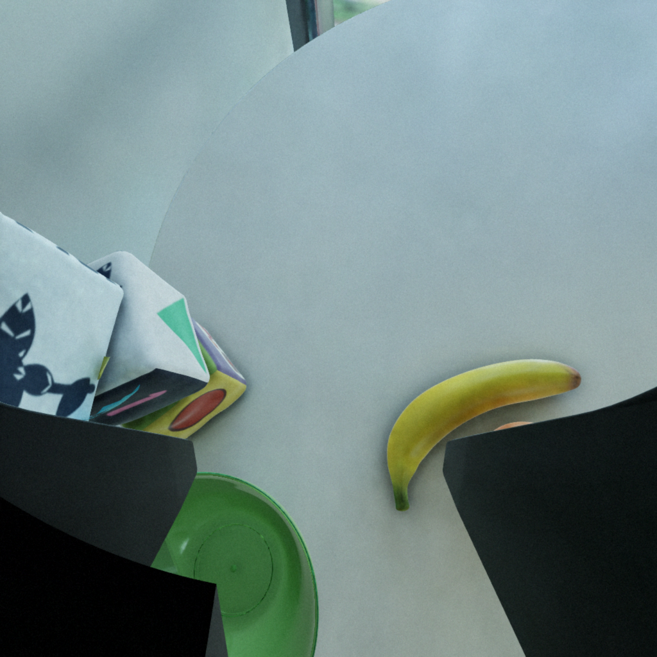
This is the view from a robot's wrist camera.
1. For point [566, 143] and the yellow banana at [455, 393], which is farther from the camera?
Point [566, 143].
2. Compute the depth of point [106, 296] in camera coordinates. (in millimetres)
183 mm.
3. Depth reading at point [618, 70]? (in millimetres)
428 mm.
